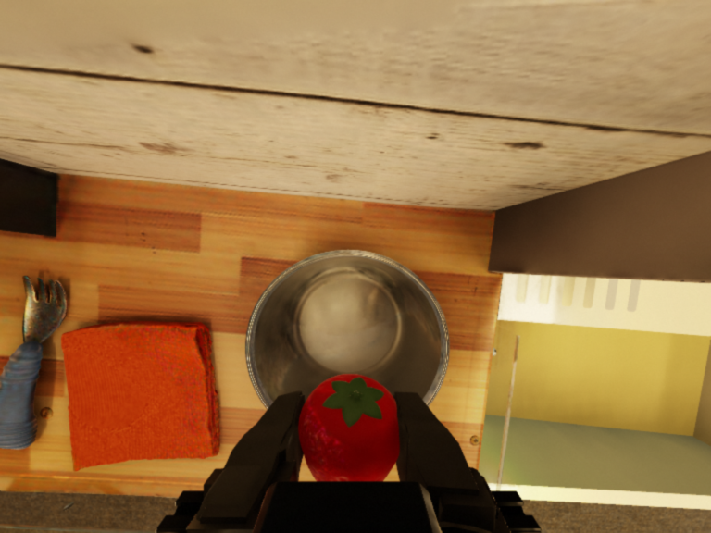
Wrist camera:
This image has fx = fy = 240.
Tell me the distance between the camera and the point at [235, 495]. About 6.2 cm.
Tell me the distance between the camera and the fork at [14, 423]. About 16.9 cm.
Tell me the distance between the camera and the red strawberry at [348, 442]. About 8.2 cm.
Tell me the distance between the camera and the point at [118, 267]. About 17.9 cm.
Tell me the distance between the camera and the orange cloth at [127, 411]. About 17.8 cm.
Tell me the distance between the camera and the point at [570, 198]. About 12.1 cm.
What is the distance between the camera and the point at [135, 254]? About 17.9 cm.
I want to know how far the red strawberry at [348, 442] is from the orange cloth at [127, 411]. About 19.6 cm.
